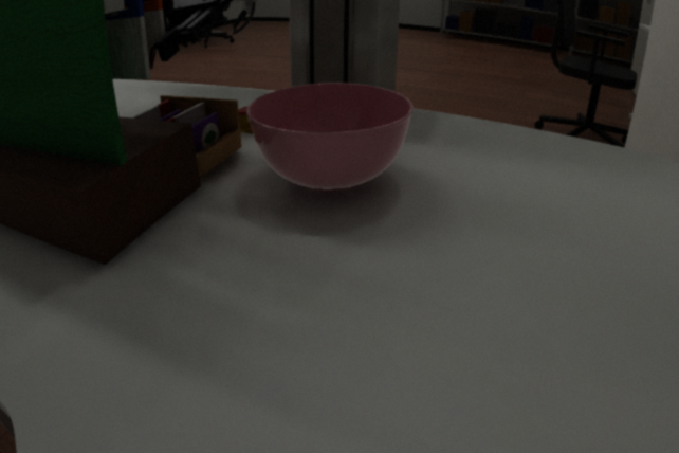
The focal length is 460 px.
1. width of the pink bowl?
~0.127 m
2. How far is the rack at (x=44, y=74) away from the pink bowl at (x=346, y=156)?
~0.262 m
